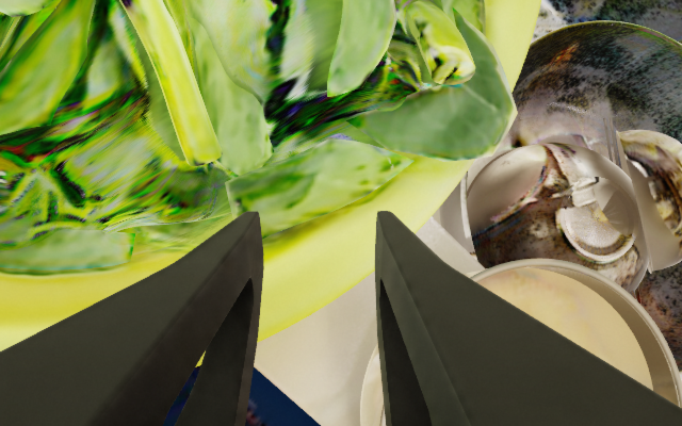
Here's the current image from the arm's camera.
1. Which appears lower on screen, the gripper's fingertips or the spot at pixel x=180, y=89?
the gripper's fingertips
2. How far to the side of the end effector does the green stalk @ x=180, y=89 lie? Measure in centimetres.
4.3 to the left
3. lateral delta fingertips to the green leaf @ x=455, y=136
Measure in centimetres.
4.2 to the right
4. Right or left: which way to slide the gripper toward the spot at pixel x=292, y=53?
left
